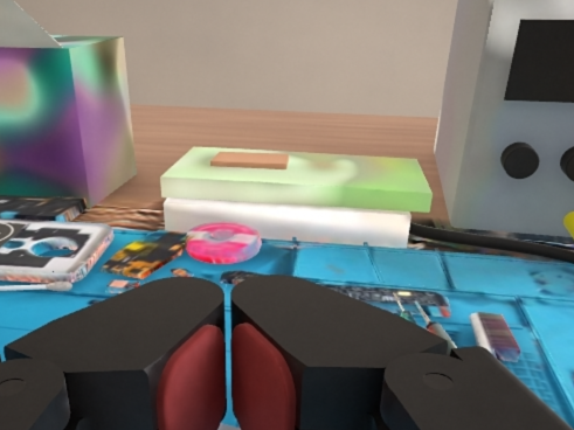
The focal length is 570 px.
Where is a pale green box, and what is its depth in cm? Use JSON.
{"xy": [360, 177], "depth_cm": 38.0}
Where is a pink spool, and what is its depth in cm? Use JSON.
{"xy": [209, 243], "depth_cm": 34.4}
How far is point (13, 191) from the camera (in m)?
0.442
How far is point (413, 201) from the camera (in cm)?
35.7
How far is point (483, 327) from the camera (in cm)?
26.4
